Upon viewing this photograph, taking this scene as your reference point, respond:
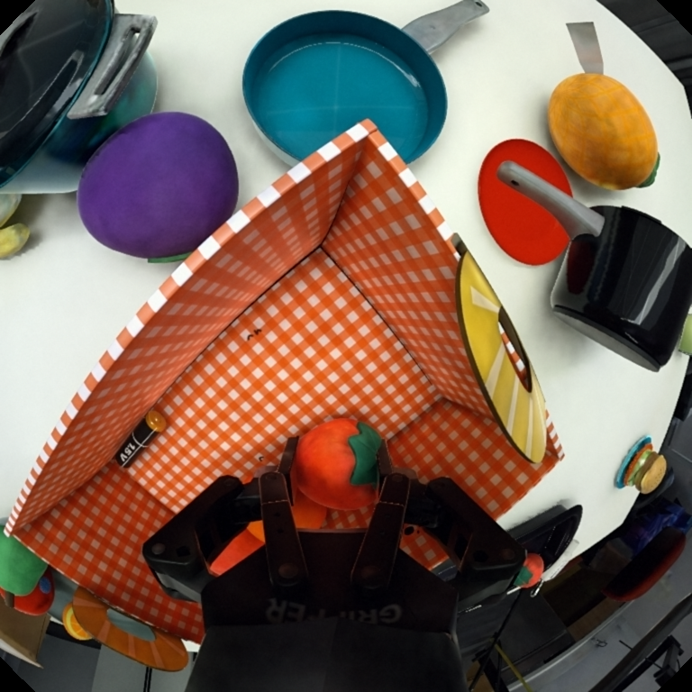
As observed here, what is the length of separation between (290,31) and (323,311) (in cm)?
17.3

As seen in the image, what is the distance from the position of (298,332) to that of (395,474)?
0.301 ft

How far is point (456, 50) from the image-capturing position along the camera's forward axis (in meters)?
0.151

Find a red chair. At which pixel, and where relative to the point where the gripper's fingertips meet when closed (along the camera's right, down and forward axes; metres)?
(627, 575), offset (1.085, 0.817, 0.469)

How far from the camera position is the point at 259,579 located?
82 mm

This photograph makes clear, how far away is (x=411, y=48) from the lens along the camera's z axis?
132 mm

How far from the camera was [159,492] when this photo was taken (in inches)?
7.44

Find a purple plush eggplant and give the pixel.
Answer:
[129,186]

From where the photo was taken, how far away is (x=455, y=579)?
85mm

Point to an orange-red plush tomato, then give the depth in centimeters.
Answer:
(342, 456), 15.0 centimeters

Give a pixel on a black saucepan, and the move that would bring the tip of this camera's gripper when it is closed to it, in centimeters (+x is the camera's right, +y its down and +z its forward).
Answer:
[619,277], offset (17.0, -10.3, -4.2)

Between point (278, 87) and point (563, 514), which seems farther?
point (563, 514)

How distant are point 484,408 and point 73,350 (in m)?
0.263

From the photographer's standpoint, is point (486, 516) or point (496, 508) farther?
point (496, 508)

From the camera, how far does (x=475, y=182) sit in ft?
0.604

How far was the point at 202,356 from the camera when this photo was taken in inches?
6.96

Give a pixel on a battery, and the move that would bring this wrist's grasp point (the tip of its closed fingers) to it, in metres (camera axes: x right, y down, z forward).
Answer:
(150,424), offset (-0.112, -0.015, -0.018)

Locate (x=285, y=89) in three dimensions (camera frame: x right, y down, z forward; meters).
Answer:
(-0.036, -0.151, 0.144)

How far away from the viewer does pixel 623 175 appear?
0.142 m

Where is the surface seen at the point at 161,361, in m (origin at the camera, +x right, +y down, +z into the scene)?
(-0.076, 0.006, 0.117)

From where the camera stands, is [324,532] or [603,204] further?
[603,204]

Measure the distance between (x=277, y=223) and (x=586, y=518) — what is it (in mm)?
592
